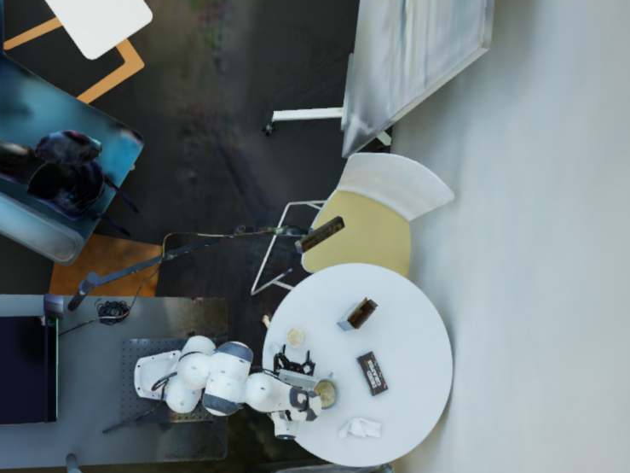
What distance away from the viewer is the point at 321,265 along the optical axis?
3.488 meters

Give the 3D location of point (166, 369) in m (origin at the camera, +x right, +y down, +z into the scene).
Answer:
(-0.521, 0.466, 2.958)

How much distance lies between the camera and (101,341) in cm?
306.7

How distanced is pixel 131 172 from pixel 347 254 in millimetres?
1234

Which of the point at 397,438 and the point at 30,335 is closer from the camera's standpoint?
the point at 30,335

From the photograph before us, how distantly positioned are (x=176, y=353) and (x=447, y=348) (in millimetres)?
1044

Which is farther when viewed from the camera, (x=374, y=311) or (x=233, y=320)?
(x=233, y=320)

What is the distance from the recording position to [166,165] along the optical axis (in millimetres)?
4162

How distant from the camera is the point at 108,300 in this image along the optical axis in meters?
3.101

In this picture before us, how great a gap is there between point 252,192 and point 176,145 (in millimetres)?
446

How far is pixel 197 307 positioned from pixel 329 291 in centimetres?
50.5

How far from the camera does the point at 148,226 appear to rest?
4083 millimetres

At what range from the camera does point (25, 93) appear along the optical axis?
3.603m

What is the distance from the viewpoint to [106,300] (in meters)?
3.080

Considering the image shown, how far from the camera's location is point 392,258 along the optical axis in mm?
3603

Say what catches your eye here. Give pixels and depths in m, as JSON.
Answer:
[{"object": "black rectangular slab", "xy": [6, 347], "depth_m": 2.859}, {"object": "crumpled white sheet", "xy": [355, 427], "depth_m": 3.101}, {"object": "dark box", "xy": [367, 365], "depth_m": 3.151}]

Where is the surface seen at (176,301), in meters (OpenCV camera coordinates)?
(-0.523, 0.246, 3.173)

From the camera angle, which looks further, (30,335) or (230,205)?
(230,205)
